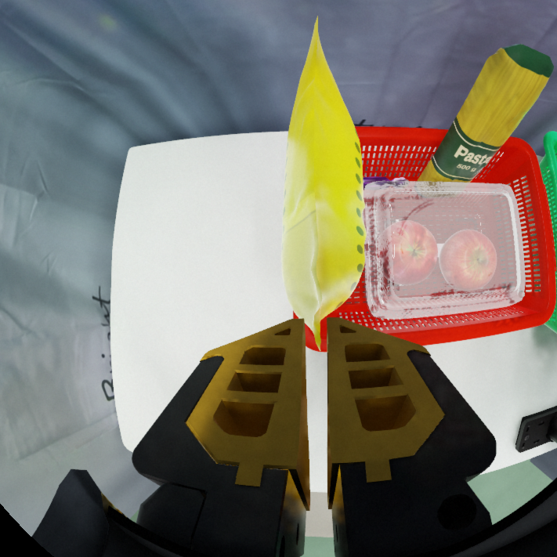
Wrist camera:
Query: Tell me which of the yellow spaghetti package located at [502, 90] and the spot at [313, 493] is more distant from the lens.
Result: The spot at [313, 493].
Query: Report the depth value at the spot at [453, 435]. A rough figure will do. Spell it out.
Result: Three centimetres.
Query: Say the depth of the spot at [435, 339]. A rough figure will do. Spell it out.
Result: Twenty-eight centimetres.
Query: how far away is the spot at [167, 442] from the camera in this shot
A rough figure will do. Spell it out.
Result: Four centimetres.
Query: depth from camera for the spot at [303, 104]
A rough figure will do. Spell it out.
Result: Eleven centimetres.
